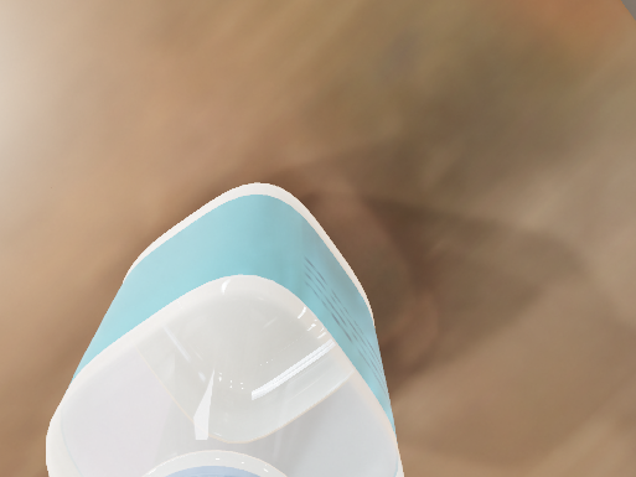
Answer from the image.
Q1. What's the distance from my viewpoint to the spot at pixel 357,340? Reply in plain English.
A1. About 27.3 cm.

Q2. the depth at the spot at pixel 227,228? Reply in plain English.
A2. About 28.8 cm.

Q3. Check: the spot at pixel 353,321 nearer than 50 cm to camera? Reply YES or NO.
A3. YES.

